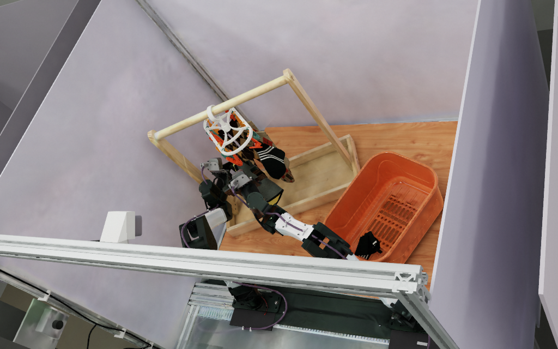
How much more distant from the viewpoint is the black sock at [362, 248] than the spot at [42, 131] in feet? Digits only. 0.9
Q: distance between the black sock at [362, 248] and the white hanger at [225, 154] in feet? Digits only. 1.9
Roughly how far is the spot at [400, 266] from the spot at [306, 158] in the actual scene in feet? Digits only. 5.0
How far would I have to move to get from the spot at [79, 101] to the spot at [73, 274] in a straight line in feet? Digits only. 1.8
